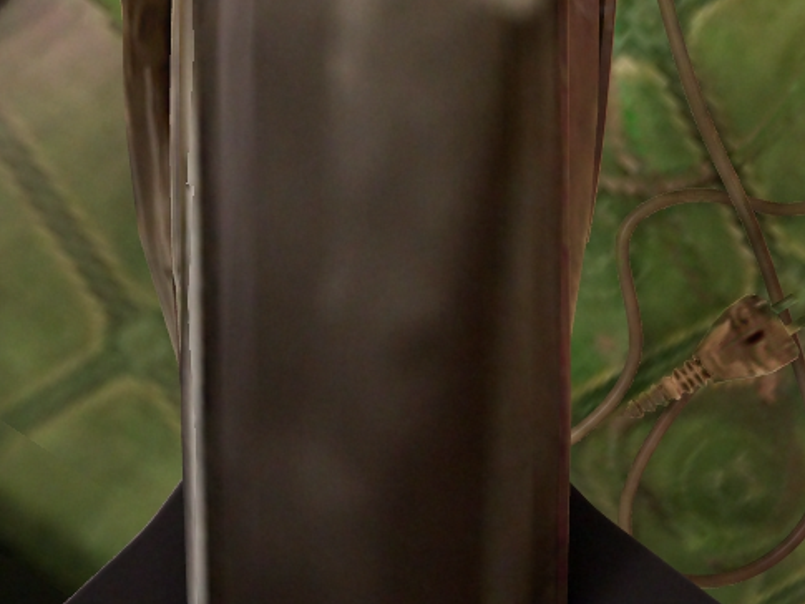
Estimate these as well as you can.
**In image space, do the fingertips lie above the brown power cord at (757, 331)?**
Nope

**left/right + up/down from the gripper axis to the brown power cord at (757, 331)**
Right by 7.3 inches / down by 5.5 inches

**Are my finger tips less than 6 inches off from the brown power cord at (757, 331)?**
Nope

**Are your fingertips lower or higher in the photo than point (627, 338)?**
Lower

